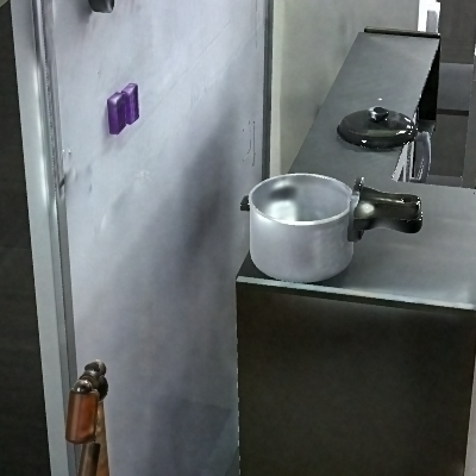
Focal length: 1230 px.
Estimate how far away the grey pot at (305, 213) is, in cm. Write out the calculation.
Actual size ≈ 19.8 cm
Opposite edges: (250, 228), (419, 228)
Apparent size = 419 − 250 = 169 px
Depth = focal length × actual size ÷ apparent size = 1230 × 19.8 ÷ 169 = 144.1 cm
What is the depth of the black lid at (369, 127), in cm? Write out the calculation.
Actual size ≈ 11.7 cm
Opposite edges: (336, 127), (416, 127)
Apparent size = 416 − 336 = 80 px
Depth = focal length × actual size ÷ apparent size = 1230 × 11.7 ÷ 80 = 179.9 cm
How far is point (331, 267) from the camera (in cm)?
144.2
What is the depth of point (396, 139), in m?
1.780
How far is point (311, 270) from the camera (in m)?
1.433
